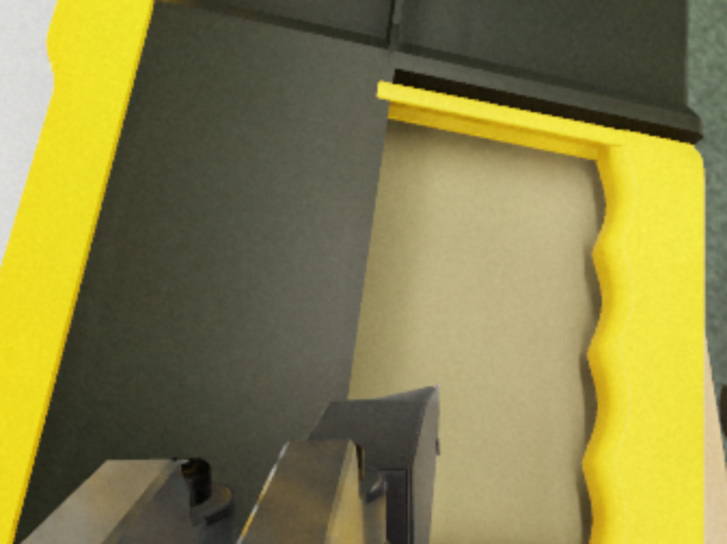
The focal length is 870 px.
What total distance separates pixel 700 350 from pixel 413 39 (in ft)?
0.33

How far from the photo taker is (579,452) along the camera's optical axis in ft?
0.65

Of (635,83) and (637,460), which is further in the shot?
(635,83)

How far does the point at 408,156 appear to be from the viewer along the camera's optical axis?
21.1 cm

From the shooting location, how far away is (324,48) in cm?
19.9

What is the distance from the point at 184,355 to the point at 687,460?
0.11 meters

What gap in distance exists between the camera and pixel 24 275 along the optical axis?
0.579 ft

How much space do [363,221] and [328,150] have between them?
0.059 feet

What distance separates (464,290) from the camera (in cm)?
20.4

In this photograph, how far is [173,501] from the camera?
0.07 meters

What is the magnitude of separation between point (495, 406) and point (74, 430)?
87 mm

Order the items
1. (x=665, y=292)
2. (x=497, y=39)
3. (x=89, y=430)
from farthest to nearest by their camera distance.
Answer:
(x=497, y=39), (x=665, y=292), (x=89, y=430)

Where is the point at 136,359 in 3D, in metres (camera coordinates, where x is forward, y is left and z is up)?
(0.176, 0.043, -0.016)

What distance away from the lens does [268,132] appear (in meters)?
0.19

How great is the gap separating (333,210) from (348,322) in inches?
0.97

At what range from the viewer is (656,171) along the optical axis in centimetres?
20.4

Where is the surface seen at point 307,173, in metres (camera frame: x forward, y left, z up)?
(0.190, 0.012, 0.021)

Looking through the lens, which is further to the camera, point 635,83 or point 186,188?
point 635,83

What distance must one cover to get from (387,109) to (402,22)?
3.0 cm

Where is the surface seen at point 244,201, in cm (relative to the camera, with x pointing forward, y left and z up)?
(18.7, 2.4, 1.5)

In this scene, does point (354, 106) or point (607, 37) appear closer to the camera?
point (354, 106)

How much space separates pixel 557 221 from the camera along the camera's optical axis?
0.21 metres

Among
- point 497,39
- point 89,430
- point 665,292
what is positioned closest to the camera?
point 89,430
